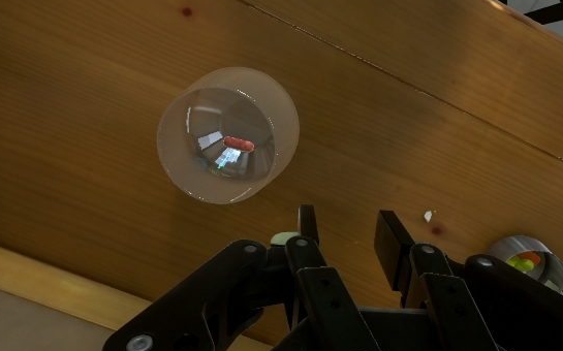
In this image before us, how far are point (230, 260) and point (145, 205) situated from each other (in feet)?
0.812

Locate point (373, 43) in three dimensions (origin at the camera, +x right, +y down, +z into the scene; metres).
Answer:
(0.076, -0.108, 0.272)

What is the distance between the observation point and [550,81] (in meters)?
0.270

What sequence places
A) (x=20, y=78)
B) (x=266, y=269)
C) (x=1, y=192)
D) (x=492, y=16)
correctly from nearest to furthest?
(x=266, y=269) < (x=492, y=16) < (x=20, y=78) < (x=1, y=192)

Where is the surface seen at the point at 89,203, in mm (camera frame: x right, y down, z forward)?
(-183, 27, 330)

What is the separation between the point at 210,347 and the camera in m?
0.074

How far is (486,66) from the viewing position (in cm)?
27.0

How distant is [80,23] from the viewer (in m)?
0.285

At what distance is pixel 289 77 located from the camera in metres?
0.284

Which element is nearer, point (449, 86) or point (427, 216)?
point (449, 86)

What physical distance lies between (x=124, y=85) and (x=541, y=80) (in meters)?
0.353

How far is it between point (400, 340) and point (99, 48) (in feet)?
1.023

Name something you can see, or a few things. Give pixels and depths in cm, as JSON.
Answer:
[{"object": "red jelly sweet", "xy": [230, 141], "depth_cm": 28.2}, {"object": "clear stemless glass", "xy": [183, 141], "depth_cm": 25.8}]

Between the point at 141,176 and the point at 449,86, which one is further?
the point at 141,176

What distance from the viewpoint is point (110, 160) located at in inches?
12.45

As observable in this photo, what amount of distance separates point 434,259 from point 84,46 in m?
0.311

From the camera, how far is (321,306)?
8.2 cm

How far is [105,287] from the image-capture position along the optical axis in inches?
13.75
